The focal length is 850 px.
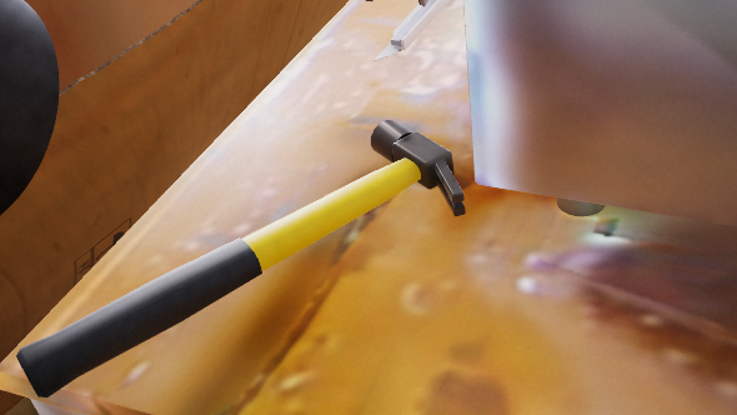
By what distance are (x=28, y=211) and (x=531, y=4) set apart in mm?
708

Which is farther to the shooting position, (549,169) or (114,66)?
(114,66)

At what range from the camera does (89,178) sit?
1023mm

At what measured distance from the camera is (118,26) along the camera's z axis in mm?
1531

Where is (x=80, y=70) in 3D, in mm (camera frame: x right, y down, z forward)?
(-501, -238, 1489)

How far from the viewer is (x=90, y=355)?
485 millimetres

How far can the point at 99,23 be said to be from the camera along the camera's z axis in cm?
149.7

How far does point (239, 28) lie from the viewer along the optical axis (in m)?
1.145

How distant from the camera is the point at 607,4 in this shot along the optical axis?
413 millimetres

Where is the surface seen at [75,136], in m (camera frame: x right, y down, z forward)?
(-0.325, -0.078, 0.950)

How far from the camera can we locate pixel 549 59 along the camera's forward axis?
1.459 ft

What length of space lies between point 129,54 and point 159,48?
0.051m

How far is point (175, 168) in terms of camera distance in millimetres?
1236

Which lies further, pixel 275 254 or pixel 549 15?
pixel 275 254

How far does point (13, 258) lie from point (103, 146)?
0.164 metres

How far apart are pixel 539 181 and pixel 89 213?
735 millimetres

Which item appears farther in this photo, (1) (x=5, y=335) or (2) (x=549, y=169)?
(1) (x=5, y=335)
